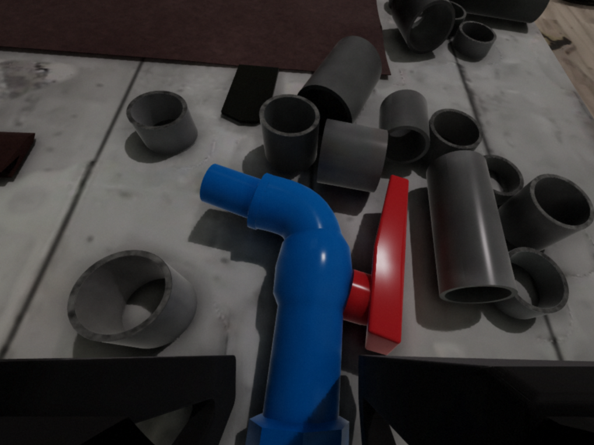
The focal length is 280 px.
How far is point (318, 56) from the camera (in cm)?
16.9
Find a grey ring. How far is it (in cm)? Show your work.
Pixel: (92, 296)
Opposite edges: (125, 345), (140, 250)
Apparent span = √((140 − 125)² + (345 − 250)²) = 96 px
Real span ≈ 2.6 cm
Depth = focal length × real span ÷ apparent span = 280 × 2.6 ÷ 96 = 7.6 cm
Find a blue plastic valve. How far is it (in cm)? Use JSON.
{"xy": [309, 375], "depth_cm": 7.2}
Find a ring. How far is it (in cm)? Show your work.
Pixel: (477, 34)
Opposite edges: (456, 31), (491, 47)
Apparent span = √((491 − 456)² + (47 − 31)²) = 38 px
Real span ≈ 2.5 cm
Depth = focal length × real span ÷ apparent span = 280 × 2.5 ÷ 38 = 18.4 cm
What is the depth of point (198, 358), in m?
0.063
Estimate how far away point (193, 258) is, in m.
0.105
